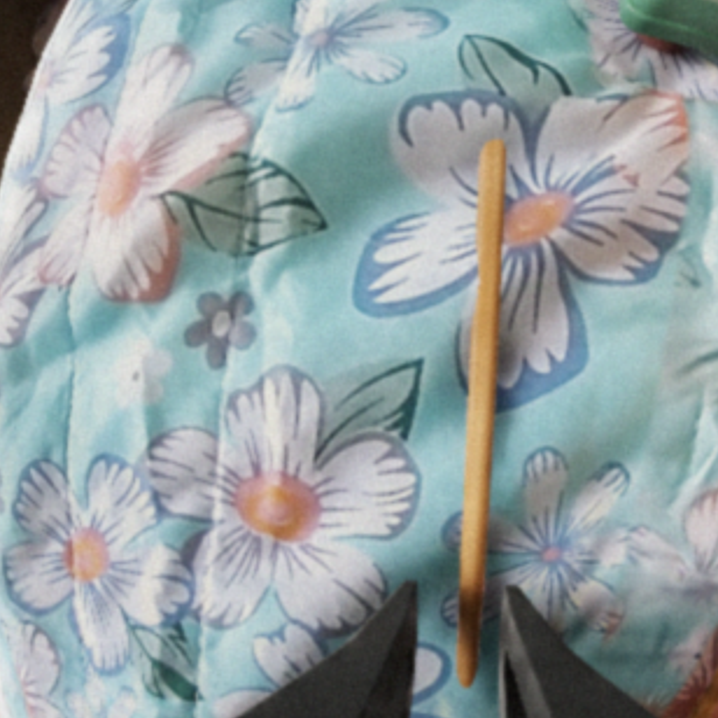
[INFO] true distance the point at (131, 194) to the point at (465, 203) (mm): 82
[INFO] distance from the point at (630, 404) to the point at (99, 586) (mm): 155
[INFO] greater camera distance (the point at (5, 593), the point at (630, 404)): point at (5, 593)
